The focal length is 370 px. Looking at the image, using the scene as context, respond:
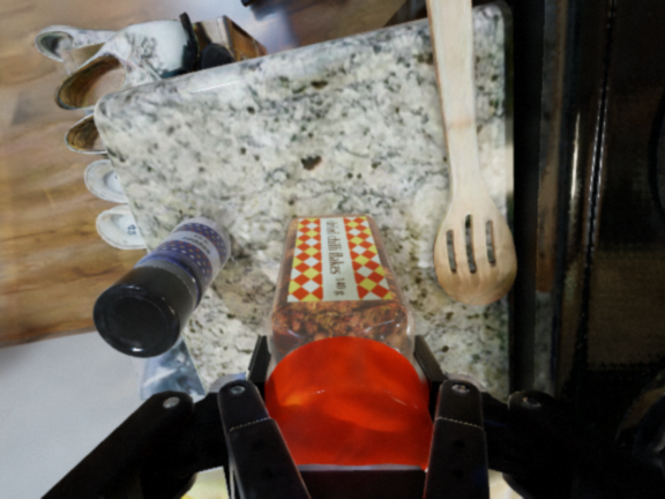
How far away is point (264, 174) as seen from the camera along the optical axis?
267 mm

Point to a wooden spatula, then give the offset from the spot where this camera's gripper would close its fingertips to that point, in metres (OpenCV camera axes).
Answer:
(464, 158), offset (0.088, -0.108, 0.096)

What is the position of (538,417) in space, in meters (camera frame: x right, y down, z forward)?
(0.055, 0.045, 0.103)

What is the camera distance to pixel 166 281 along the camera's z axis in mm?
187

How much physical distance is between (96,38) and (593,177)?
1.11 metres

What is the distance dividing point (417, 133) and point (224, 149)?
0.445ft

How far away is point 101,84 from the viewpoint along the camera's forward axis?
58.0cm

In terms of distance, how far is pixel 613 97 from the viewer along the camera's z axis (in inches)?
8.02

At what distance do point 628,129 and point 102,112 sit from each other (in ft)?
1.06

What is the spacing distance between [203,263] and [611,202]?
24.8 cm

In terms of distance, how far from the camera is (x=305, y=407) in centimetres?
10.7

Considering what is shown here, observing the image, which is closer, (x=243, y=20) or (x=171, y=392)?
(x=171, y=392)

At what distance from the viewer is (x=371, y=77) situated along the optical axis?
0.803 ft

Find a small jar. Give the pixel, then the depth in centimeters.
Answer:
(209, 243), 24.7 centimeters

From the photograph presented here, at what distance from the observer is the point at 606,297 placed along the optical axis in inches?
9.93

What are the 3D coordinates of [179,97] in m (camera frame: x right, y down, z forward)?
(-0.104, -0.102, 0.245)

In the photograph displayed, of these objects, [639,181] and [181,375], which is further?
[181,375]

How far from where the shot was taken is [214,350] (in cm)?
32.5

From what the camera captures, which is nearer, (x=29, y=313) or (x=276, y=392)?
(x=276, y=392)
